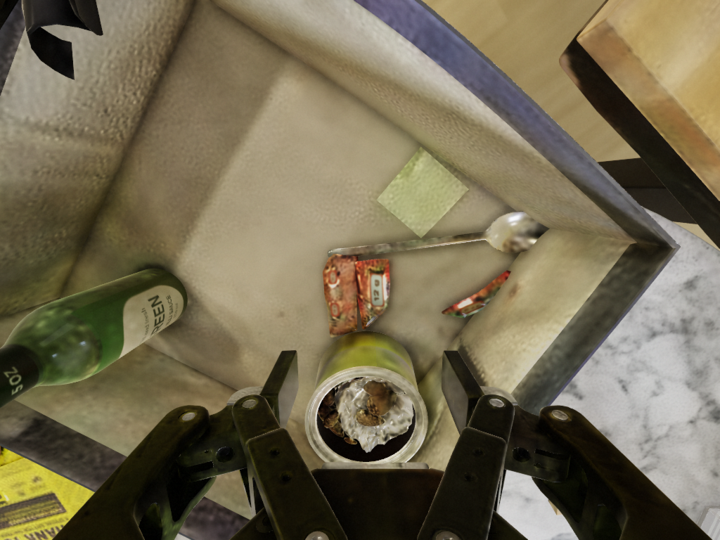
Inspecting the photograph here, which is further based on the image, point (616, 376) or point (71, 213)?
point (616, 376)

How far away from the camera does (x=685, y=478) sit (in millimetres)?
326

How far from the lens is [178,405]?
0.820ft

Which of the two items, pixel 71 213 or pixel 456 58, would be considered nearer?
pixel 456 58

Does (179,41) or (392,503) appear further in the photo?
(179,41)

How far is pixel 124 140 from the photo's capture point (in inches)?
9.29

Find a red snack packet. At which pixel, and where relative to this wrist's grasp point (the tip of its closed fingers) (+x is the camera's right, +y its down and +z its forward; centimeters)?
(339, 318), offset (-2.1, -0.6, 10.6)

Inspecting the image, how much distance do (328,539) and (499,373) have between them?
0.573 ft

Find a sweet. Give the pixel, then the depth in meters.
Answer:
(463, 306), 0.268 meters

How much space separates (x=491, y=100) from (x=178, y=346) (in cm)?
29.4

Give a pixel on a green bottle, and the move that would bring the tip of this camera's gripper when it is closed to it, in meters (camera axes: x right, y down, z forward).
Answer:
[94,328], offset (-0.152, -0.014, 0.015)

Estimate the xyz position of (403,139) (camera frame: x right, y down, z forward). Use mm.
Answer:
(32, -97, 244)

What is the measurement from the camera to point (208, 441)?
10.5cm

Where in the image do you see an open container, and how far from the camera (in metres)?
(361, 393), 0.256 metres

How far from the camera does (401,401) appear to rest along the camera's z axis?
250 millimetres

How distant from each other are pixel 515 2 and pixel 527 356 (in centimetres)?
105.4

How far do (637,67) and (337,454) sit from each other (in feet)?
1.024

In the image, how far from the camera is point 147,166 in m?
0.248

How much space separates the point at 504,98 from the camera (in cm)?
14.2

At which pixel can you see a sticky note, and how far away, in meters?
[415, 186], 0.250 meters

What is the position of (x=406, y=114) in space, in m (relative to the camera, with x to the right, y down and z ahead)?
(0.030, -0.101, 0.212)

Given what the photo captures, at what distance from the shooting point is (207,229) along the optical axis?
0.260 m

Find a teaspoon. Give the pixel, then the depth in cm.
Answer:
[508,227], 25.8 cm
